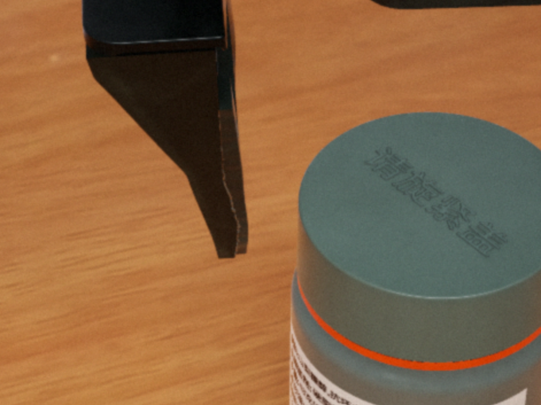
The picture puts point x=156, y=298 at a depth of 54.4 centimeters.
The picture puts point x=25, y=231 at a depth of 56.1 centimeters.
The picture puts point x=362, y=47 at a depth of 61.3 centimeters.
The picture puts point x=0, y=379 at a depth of 52.5 centimeters.
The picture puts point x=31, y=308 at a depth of 54.1 centimeters.
